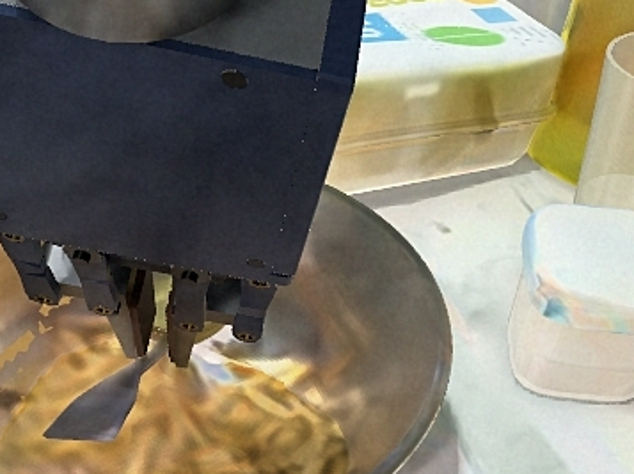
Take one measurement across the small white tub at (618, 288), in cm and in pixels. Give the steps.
Actual span ≈ 9.7 cm
Edge pixels: (597, 402), (624, 209)
Span in pixels = sqrt((624 - 597)^2 + (402 - 209)^2) = 195 px
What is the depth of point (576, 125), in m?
0.518
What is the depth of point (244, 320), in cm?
23.6
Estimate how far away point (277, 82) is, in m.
0.124
